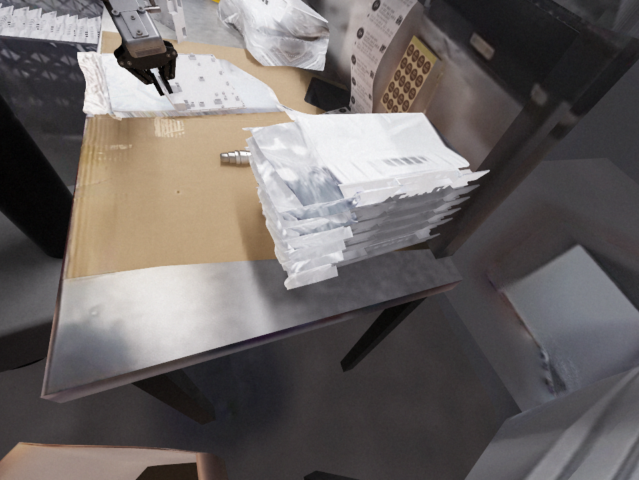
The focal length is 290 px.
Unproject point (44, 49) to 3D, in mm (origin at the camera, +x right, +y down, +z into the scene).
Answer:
(-764, -545, 957)

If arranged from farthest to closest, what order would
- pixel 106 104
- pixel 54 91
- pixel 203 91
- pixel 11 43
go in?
pixel 54 91 → pixel 11 43 → pixel 203 91 → pixel 106 104

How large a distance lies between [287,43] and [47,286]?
89.8 cm

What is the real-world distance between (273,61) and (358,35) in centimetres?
29.2

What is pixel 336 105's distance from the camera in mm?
743

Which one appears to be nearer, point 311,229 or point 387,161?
point 311,229

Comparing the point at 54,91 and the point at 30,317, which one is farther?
the point at 54,91

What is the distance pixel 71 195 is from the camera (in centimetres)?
86.1

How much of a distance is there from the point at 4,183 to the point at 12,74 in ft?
1.68

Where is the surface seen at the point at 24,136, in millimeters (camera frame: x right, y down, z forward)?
(-594, -215, 699)

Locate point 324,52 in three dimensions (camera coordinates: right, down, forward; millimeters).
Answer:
(26, -521, 807)

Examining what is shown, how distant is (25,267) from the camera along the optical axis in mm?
910

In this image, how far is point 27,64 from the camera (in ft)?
3.20

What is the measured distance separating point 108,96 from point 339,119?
47.1cm

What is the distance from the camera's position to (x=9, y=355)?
2.910ft

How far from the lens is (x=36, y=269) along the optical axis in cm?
91.1

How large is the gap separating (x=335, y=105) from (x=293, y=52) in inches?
7.14

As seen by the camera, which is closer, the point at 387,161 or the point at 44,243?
the point at 387,161

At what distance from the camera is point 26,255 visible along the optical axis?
0.93 meters

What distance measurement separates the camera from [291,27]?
2.456 feet

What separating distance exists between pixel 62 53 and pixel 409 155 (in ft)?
3.71

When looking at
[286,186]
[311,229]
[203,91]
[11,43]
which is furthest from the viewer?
[11,43]

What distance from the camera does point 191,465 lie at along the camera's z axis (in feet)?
2.85
